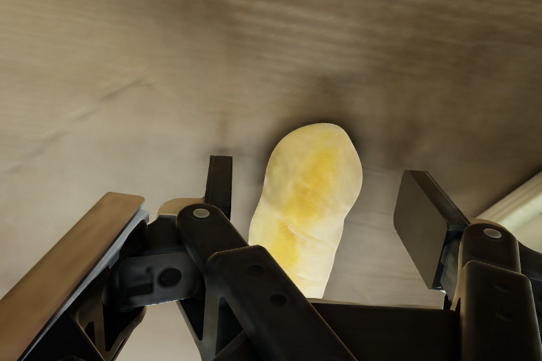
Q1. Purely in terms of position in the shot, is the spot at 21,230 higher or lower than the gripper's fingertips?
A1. lower

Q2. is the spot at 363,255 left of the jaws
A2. no

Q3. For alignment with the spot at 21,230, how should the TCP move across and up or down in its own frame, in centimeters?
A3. left 11.2 and down 2.9

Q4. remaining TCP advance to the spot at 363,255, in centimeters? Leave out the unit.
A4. 1.6

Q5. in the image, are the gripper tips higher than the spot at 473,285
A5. yes

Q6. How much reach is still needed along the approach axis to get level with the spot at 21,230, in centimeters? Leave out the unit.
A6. 1.3

